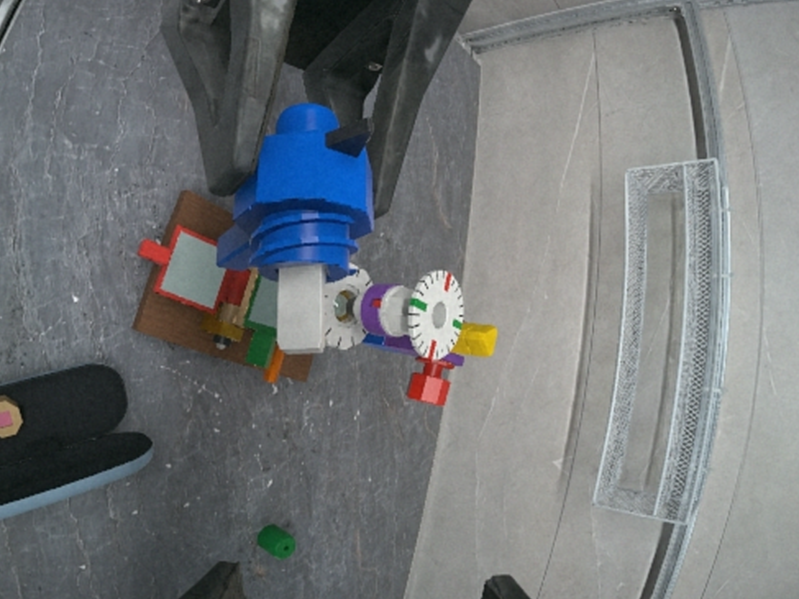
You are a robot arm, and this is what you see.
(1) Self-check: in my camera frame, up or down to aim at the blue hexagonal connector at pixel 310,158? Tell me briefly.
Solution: Direction: up.
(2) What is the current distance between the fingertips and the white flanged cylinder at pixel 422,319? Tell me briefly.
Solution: It's 20.2 centimetres.
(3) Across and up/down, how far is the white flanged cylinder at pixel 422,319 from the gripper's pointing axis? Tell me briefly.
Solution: Shift 2.8 centimetres to the right and 1.1 centimetres down.
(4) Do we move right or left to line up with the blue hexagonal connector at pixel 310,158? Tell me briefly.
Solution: Easy: left.
